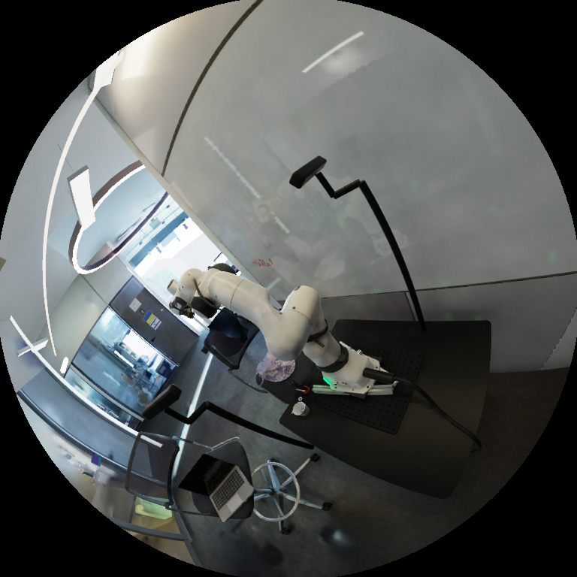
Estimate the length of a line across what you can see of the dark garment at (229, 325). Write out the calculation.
Actual size ≈ 24.4 cm
Endpoints: (213, 319), (247, 333)
Size in the image = √((247 − 213)² + (333 − 319)²) = 37 px
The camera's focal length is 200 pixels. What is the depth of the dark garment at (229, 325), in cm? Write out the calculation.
Distance = focal length × actual size ÷ size in the image = 200 × 24.4 ÷ 37 = 131.9 cm
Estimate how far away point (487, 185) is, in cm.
30.9
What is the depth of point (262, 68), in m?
0.345
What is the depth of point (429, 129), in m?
0.310
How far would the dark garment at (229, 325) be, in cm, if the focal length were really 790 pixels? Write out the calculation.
Distance = focal length × actual size ÷ size in the image = 790 × 24.4 ÷ 37 = 521.0 cm
